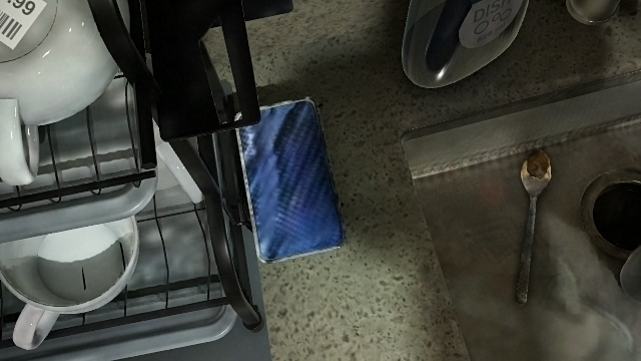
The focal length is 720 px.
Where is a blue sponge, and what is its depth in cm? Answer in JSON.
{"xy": [287, 226], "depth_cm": 61.9}
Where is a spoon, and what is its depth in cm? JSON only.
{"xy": [535, 166], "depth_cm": 86.1}
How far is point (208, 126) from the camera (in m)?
0.407
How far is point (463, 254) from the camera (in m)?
0.839
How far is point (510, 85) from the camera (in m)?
0.740
